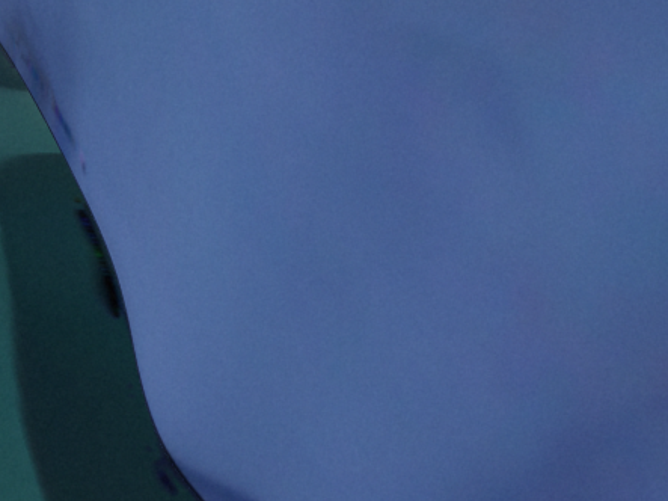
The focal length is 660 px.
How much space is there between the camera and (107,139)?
62.6 cm

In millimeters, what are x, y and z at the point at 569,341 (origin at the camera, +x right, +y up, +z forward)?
(81, -34, 262)

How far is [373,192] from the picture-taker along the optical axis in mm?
322

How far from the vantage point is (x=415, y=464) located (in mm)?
314

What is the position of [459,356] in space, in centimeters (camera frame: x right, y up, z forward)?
(4.9, -4.5, 29.5)

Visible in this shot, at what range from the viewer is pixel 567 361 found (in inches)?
10.38

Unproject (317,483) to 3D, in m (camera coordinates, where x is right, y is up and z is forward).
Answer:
(-0.012, -0.129, 0.366)

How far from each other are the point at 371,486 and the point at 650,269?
16.6cm

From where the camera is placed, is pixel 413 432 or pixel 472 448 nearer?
pixel 472 448

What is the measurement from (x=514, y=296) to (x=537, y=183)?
44 mm

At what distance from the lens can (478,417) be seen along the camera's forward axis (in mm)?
290

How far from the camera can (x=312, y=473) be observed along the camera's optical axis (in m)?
0.369

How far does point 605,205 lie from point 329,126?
5.26 inches

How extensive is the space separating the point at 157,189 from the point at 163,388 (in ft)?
0.521

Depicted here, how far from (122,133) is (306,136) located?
1.021 feet

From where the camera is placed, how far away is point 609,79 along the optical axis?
0.247 metres

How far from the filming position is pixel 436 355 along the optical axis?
11.95 inches

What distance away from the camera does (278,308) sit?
0.372 metres

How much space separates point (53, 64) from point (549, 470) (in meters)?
0.722
